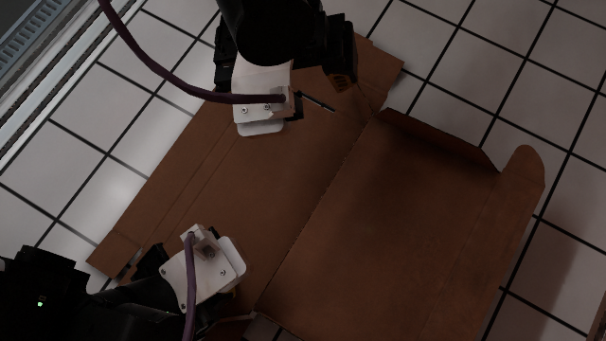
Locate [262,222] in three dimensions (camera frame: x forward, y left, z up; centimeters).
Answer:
(64.8, 4.8, -6.2)

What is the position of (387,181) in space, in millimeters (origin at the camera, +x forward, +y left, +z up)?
(604, -95, -12)

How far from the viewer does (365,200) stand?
1.964 feet

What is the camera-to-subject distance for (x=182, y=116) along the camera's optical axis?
701 millimetres

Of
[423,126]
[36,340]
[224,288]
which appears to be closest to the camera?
[36,340]

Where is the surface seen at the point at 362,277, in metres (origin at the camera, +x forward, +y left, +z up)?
(0.564, -0.062, -0.111)

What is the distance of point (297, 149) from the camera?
0.681 metres

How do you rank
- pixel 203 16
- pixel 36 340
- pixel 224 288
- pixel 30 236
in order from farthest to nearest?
pixel 203 16 → pixel 30 236 → pixel 224 288 → pixel 36 340

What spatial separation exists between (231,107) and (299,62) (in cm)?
24.8

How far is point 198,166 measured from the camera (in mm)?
674

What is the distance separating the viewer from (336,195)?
0.605m

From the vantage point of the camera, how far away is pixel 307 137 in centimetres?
68.6

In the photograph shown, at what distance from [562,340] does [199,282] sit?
40.7cm

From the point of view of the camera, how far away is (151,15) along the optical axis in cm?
75.5

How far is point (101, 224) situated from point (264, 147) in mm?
218

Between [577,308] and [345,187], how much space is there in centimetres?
29.8

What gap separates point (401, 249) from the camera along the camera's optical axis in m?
0.570

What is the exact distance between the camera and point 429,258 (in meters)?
0.563

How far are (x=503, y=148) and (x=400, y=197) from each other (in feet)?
0.590

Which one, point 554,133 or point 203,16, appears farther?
point 203,16

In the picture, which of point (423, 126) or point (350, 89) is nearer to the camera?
point (423, 126)

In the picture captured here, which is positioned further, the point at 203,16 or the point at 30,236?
the point at 203,16

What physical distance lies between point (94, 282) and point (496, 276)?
1.467ft
